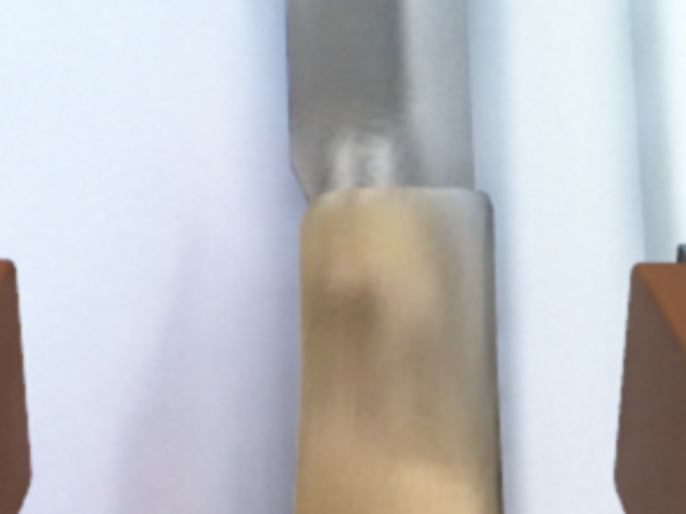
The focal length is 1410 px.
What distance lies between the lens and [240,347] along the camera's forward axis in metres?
0.171

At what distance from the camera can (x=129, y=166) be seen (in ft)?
0.588

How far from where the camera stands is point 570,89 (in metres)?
0.160

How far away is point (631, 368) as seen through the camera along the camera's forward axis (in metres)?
0.083

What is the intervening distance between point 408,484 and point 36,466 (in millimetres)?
47

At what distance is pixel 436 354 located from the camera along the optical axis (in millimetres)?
154

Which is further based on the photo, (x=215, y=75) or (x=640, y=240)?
(x=215, y=75)

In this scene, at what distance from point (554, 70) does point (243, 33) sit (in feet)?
0.148

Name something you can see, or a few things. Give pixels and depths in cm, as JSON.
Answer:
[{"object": "knife", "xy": [382, 31], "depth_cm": 17.7}]

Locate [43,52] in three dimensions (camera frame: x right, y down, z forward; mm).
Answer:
(-39, -27, 185)

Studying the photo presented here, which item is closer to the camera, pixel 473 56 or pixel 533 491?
pixel 533 491

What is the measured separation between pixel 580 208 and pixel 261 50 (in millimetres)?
52

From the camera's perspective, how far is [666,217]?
0.497 feet

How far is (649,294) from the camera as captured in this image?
3.07 inches

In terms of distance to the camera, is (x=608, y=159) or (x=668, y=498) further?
(x=608, y=159)

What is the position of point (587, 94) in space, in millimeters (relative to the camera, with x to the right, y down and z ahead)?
(28, -18, 160)

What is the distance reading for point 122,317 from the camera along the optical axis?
0.173 meters

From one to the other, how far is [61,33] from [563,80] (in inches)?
2.66
